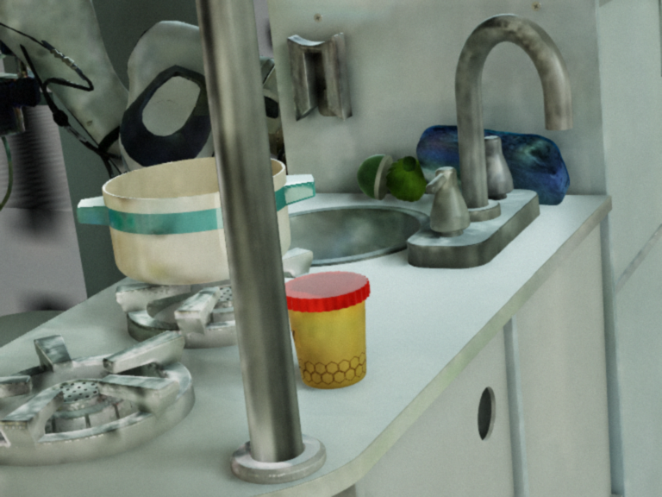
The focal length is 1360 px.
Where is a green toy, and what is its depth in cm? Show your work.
Pixel: (375, 185)
Endpoints: (369, 196), (377, 154)
Apparent size = √((377 - 369)² + (196 - 154)²) = 43 px
Actual size ≈ 3.6 cm
Distance = focal length × actual size / apparent size = 1360 × 3.6 / 43 = 113.9 cm
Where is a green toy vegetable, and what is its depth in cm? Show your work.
Pixel: (410, 177)
Endpoints: (397, 159), (413, 201)
Apparent size = √((413 - 397)² + (201 - 159)²) = 45 px
Actual size ≈ 3.7 cm
Distance = focal length × actual size / apparent size = 1360 × 3.7 / 45 = 111.8 cm
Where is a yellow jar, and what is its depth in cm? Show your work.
Pixel: (344, 345)
Endpoints: (295, 351), (366, 342)
Apparent size = √((366 - 295)² + (351 - 342)²) = 72 px
Actual size ≈ 3.9 cm
Distance = focal length × actual size / apparent size = 1360 × 3.9 / 72 = 73.7 cm
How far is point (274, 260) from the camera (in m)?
0.63
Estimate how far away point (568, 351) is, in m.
1.03
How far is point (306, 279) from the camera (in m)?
0.76
